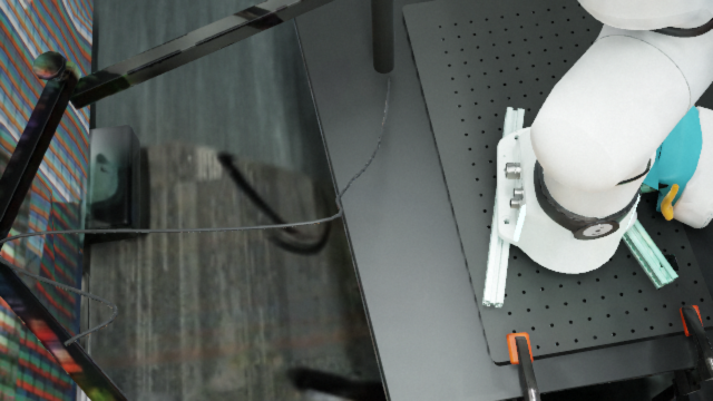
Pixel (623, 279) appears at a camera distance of 41.1 inches.
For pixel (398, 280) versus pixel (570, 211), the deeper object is pixel (398, 280).
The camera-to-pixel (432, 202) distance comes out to 44.1 inches.
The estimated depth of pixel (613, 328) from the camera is 39.9 inches.
